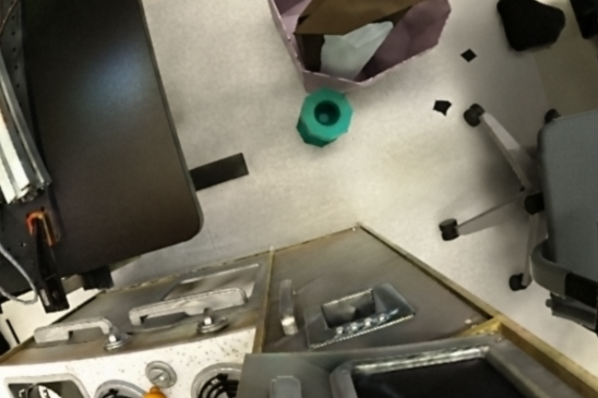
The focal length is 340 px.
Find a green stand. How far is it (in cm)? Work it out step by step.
Position in the image: (321, 115)
Edge pixels: (300, 111), (349, 125)
Apparent size = √((349 − 300)² + (125 − 111)²) = 51 px
Actual size ≈ 12.3 cm
Distance = focal length × actual size ÷ apparent size = 340 × 12.3 ÷ 51 = 82.0 cm
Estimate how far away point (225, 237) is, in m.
1.034
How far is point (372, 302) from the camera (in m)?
0.493
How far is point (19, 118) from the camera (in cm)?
28.8
